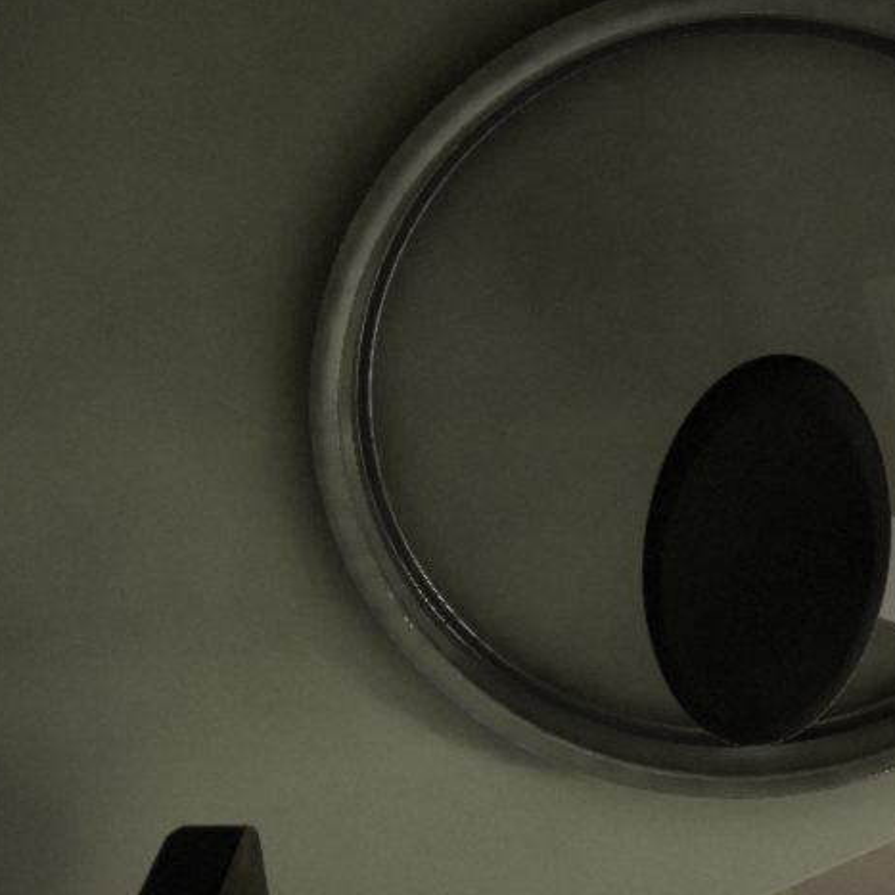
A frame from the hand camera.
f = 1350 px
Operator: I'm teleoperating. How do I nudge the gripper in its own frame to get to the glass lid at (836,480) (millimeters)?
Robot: 25mm to the right, 3mm up and 74mm forward in the gripper frame.
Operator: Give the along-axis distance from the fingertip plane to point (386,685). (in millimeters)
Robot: 128mm from the fingertips.
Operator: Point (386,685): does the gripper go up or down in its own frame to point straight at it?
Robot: In the gripper's frame, pointing straight at point (386,685) requires the gripper to move down.
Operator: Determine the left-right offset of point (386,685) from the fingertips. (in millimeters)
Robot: Maybe 52mm to the left.
